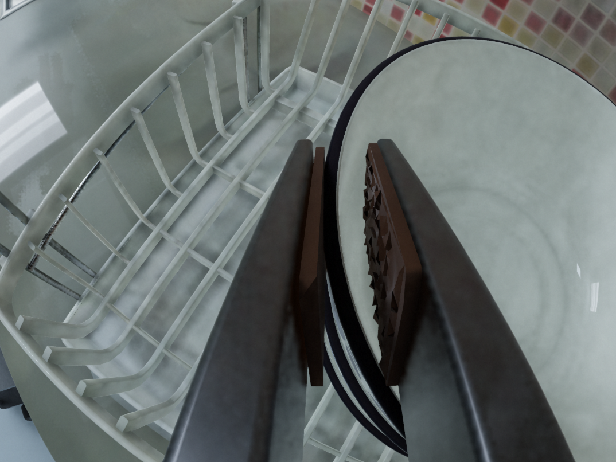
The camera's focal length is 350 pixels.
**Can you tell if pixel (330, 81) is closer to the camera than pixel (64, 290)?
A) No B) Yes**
A)

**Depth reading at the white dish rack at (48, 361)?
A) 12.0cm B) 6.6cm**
A)

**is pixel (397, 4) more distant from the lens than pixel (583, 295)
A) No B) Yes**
B)

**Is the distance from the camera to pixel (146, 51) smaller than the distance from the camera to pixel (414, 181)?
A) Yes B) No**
B)

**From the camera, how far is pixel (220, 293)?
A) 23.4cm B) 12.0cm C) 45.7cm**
A)

